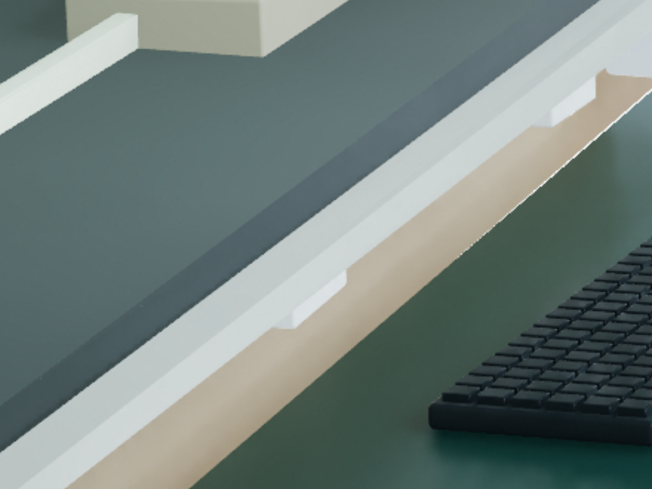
[request] In this picture, how far from the camera is the keyboard @ (589, 368) in meters? Tell me briefly.
[reply] Measured from the camera, the keyboard @ (589, 368) is 2.84 m away.
[request] In this picture, how far from the camera is the spot at (513, 368) in meters? Tell me briefly.
[reply] Measured from the camera, the spot at (513, 368) is 2.84 m away.
[request] In this picture, how far from the camera is the spot at (612, 399) in meters? Tell me briefly.
[reply] Measured from the camera, the spot at (612, 399) is 2.78 m away.
[request] In this picture, how far from the camera is the spot at (602, 337) in meters? Tell me briefly.
[reply] Measured from the camera, the spot at (602, 337) is 2.89 m away.
[request] In this picture, how far from the camera is the spot at (541, 400) in meters? Tell me briefly.
[reply] Measured from the camera, the spot at (541, 400) is 2.79 m away.
[request] In this picture, how far from the camera is the spot at (649, 369) in meters? Tell me briefly.
[reply] Measured from the camera, the spot at (649, 369) is 2.83 m away.
